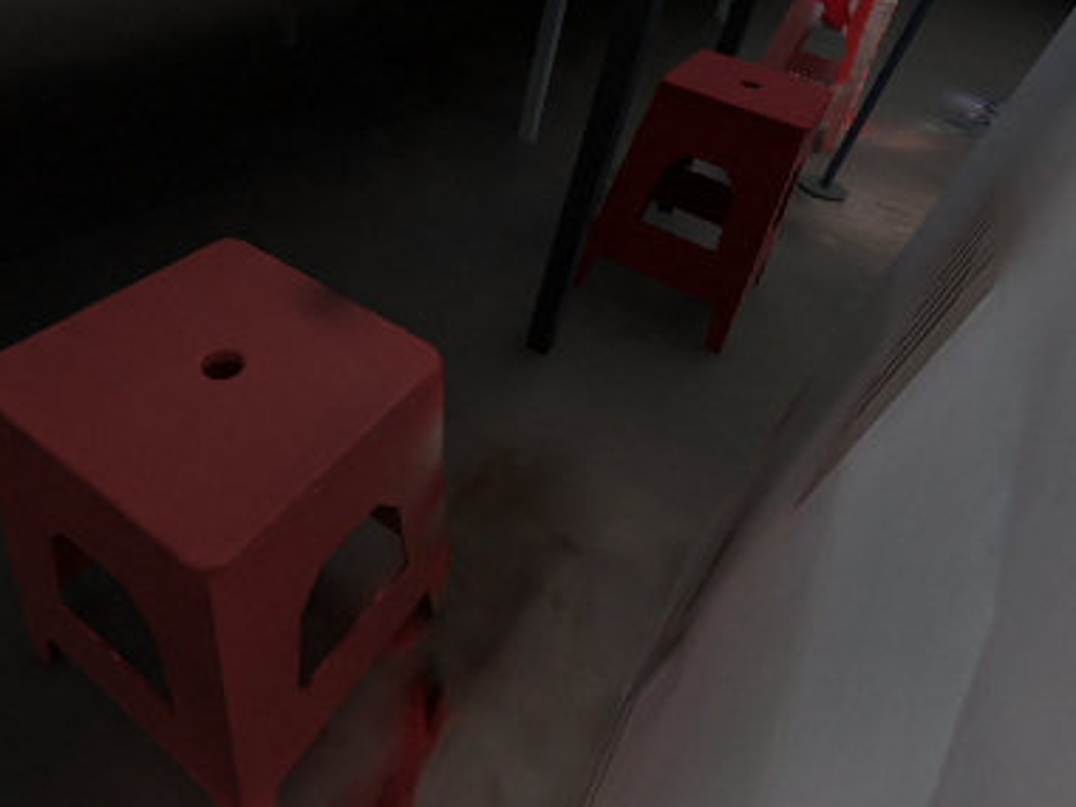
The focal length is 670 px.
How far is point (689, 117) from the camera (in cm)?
116.5
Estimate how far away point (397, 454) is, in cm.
56.7
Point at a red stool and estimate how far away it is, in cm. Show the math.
Pixel: (842, 1)
Edge pixels: (774, 34), (867, 73)
Size in the image = √((867 − 774)² + (73 − 34)²) = 101 px
Actual size ≈ 29.6 cm
Distance from the camera = focal length × actual size / size in the image = 670 × 29.6 / 101 = 196.4 cm
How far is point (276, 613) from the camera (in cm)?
49.1
